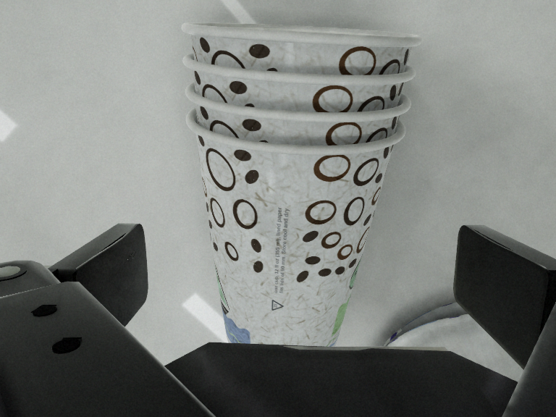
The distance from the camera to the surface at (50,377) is 32mm.
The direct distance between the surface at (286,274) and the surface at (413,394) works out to 118mm.
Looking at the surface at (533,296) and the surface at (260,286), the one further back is the surface at (260,286).
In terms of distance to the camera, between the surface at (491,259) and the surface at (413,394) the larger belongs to the surface at (491,259).
